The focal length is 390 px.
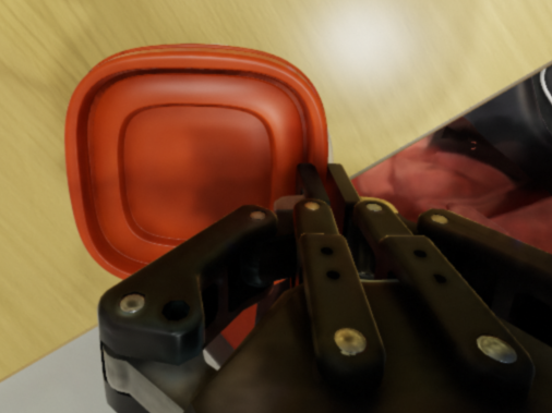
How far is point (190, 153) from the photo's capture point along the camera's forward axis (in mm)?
166

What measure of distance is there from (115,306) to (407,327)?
61 mm

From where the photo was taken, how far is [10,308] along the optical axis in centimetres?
32.2

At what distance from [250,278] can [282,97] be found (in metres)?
0.073

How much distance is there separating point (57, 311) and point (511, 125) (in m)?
0.563

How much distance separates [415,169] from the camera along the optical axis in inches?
21.17

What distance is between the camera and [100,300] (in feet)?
0.286

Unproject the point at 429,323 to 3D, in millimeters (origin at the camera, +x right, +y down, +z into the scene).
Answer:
(30, 22, 90)

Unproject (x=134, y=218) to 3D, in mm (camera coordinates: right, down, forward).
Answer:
(-66, 4, 181)

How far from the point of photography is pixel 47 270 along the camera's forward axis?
30.6 cm

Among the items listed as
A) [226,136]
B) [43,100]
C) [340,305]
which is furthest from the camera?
[43,100]

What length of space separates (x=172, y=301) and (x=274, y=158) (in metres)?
0.092

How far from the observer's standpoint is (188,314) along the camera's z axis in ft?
0.281

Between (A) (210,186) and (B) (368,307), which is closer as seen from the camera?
(B) (368,307)

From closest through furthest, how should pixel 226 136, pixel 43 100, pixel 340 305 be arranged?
pixel 340 305 < pixel 226 136 < pixel 43 100

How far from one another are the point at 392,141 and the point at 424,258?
0.581 ft

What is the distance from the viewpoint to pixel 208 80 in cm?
15.1

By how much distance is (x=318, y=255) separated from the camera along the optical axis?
0.326 ft

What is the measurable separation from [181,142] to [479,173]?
435 millimetres

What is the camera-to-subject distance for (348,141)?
0.864ft

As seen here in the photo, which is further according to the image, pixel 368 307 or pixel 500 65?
pixel 500 65

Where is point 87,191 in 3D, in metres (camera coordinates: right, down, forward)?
(-0.084, -0.008, 0.169)
